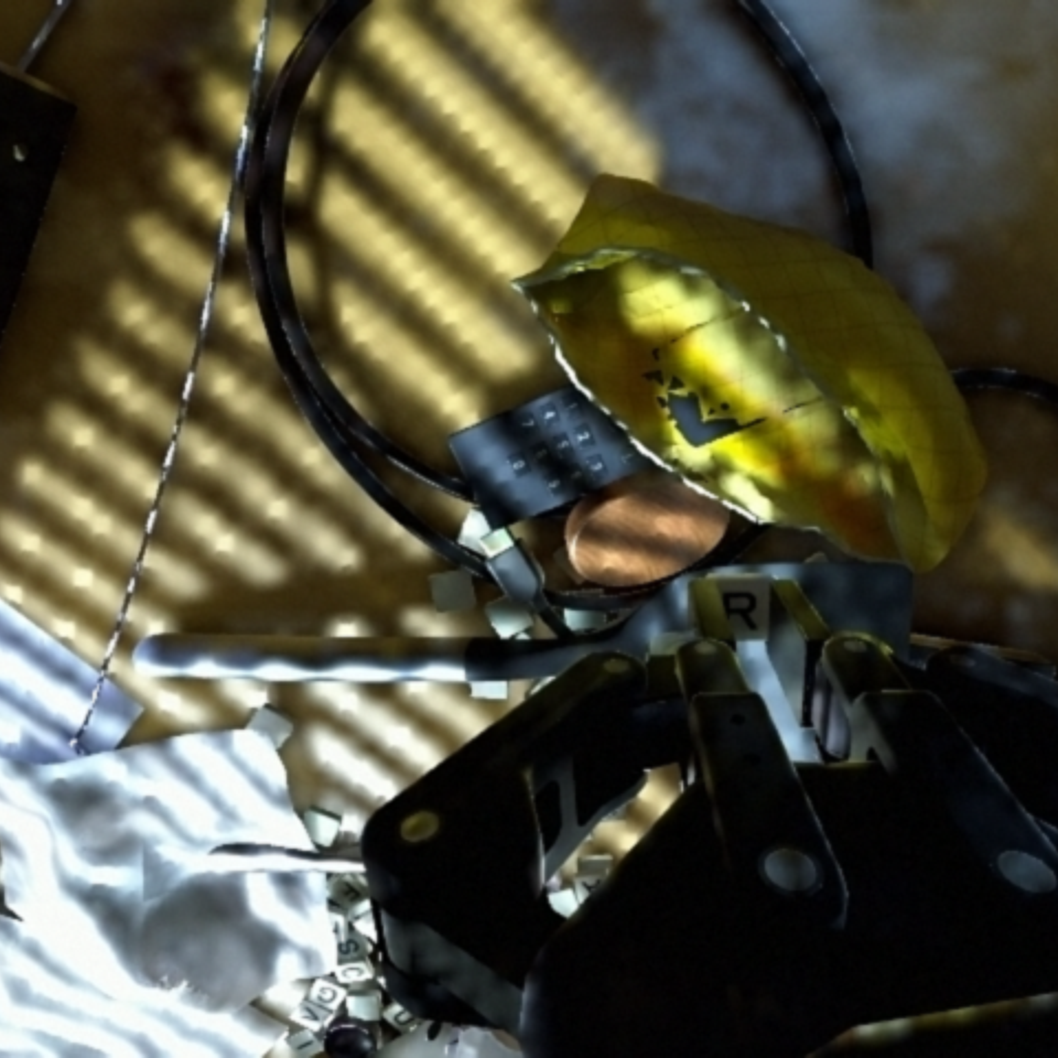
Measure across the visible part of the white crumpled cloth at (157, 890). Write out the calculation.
Real size ≈ 13.4 cm
Edges: (140, 745), (170, 1002)
Size in pixels = √((170 − 140)² + (1002 − 745)²) = 259 px
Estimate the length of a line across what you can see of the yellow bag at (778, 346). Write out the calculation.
Real size ≈ 10.3 cm
Edges: (684, 480), (845, 253)
Size in pixels = √((845 − 684)² + (480 − 253)²) = 278 px
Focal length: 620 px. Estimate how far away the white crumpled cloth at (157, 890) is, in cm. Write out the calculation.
Distance from the camera = focal length × real size ÷ size in pixels = 620 × 13.4 ÷ 259 = 32.1 cm
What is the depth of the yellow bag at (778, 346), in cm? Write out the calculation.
Distance from the camera = focal length × real size ÷ size in pixels = 620 × 10.3 ÷ 278 = 23.0 cm
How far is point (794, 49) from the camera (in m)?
0.232
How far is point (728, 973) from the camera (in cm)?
6.3
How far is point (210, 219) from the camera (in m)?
0.252
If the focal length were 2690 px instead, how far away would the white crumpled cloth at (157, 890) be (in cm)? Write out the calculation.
Distance from the camera = focal length × real size ÷ size in pixels = 2690 × 13.4 ÷ 259 = 139.2 cm
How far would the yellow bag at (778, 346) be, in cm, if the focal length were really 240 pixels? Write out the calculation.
Distance from the camera = focal length × real size ÷ size in pixels = 240 × 10.3 ÷ 278 = 8.9 cm
